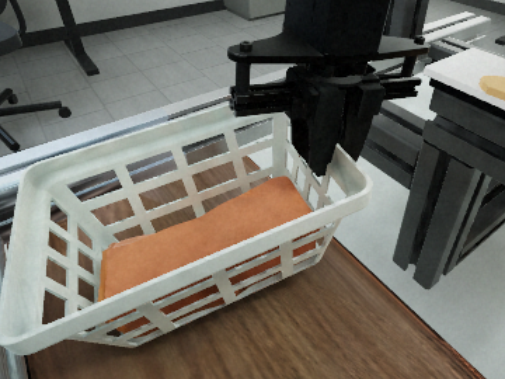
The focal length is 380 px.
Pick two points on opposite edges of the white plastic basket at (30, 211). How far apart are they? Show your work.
Actual size ≈ 15.1 cm
Edge pixels: (2, 279), (362, 169)
Size in pixels = √((362 − 2)² + (279 − 169)²) = 376 px
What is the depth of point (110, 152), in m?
0.20
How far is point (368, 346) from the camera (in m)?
0.19
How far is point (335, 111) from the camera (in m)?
0.17
